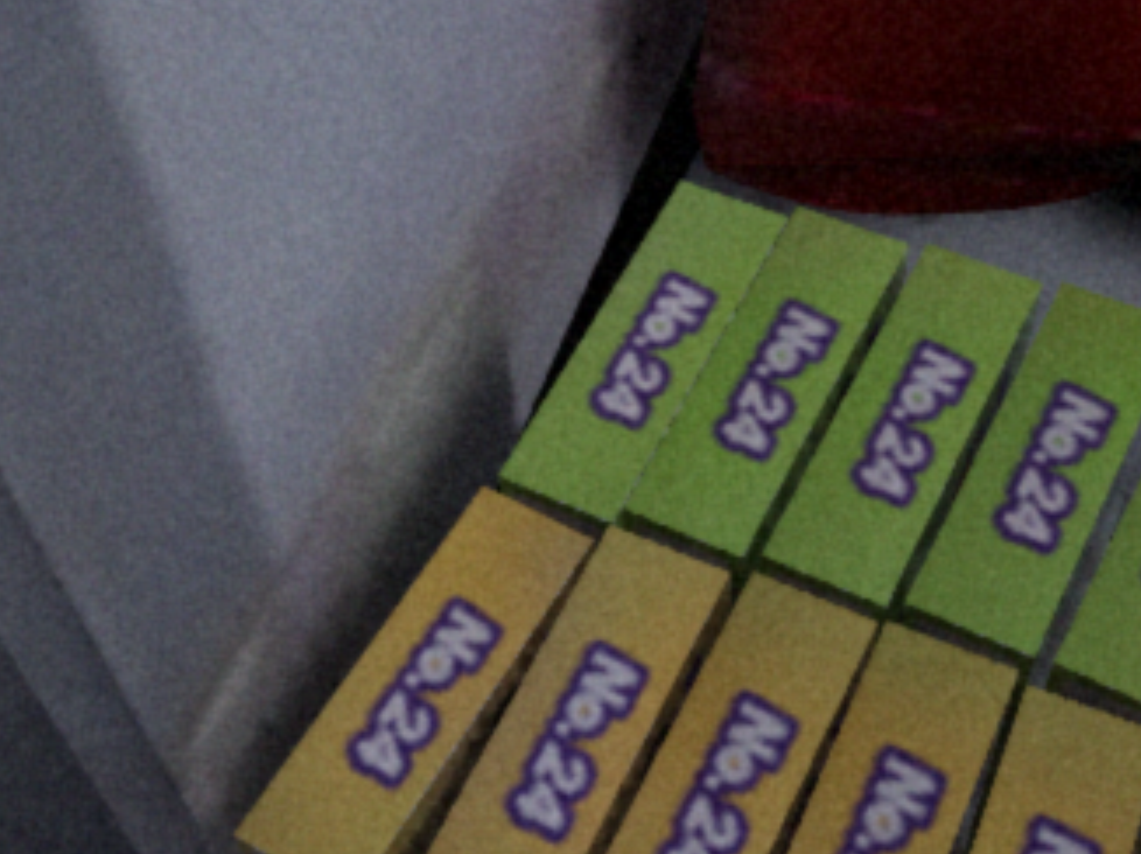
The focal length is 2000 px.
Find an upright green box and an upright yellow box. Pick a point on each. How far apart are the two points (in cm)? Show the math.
Upright green box: pixel (649, 344), depth: about 31.9 cm
Upright yellow box: pixel (1097, 782), depth: about 27.4 cm
Difference in the image plane: about 8.5 cm
Depth difference = 31.9 - 27.4 = 4.5 cm
Distance = sqrt(difference in the image plane^2 + depth difference^2) = sqrt(8.5^2 + 4.5^2) = 9.6 cm
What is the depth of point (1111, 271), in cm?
43.0
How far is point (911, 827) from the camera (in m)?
0.272
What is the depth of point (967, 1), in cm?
37.3
